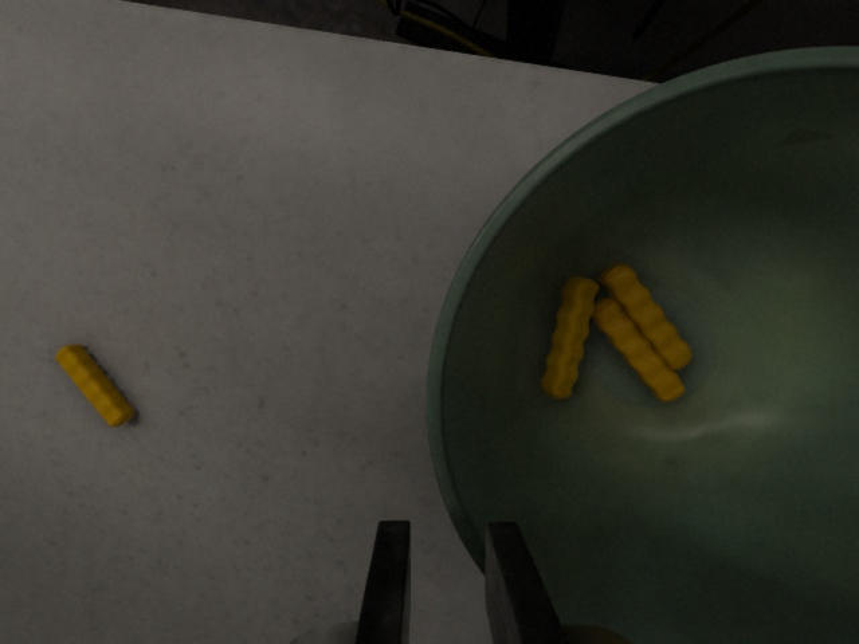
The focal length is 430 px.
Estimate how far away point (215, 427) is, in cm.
22.8
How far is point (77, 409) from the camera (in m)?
0.24
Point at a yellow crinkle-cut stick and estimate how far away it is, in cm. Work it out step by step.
Pixel: (557, 368)
Edges: (554, 398), (583, 278)
Apparent size = √((583 − 554)² + (398 − 278)²) = 123 px
True size ≈ 4.9 cm
Distance = focal length × true size / apparent size = 430 × 4.9 / 123 = 17.1 cm
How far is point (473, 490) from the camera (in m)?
0.13
